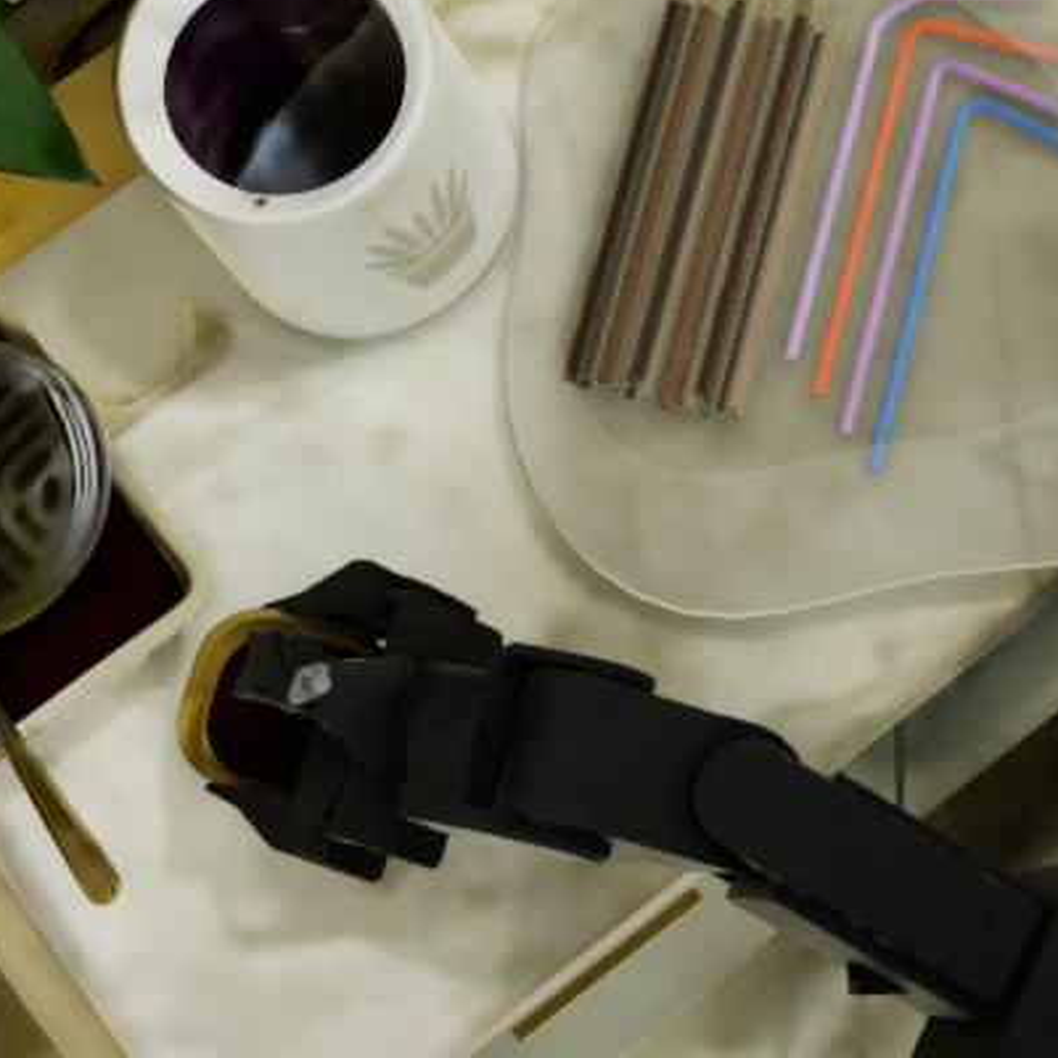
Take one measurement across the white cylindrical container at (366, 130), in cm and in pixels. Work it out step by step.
Actual size ≈ 13.1 cm
Opposite edges: (198, 232), (441, 24)
Size in the image = √((441 - 198)² + (232 - 24)²) = 320 px
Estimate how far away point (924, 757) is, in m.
1.64
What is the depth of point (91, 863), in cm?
108.2
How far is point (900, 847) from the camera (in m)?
1.04
